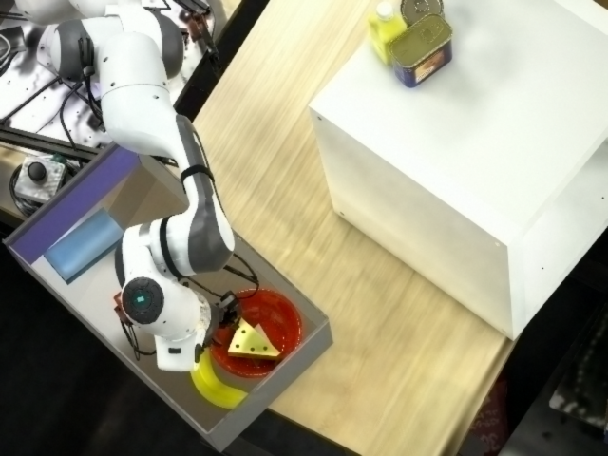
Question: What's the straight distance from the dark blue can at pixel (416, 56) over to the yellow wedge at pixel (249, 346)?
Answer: around 2.1 feet

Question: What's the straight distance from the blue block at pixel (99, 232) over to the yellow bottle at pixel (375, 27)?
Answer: around 2.4 feet

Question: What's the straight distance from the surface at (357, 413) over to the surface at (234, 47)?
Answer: around 5.4 feet

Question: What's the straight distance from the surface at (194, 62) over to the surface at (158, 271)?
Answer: around 3.0 feet

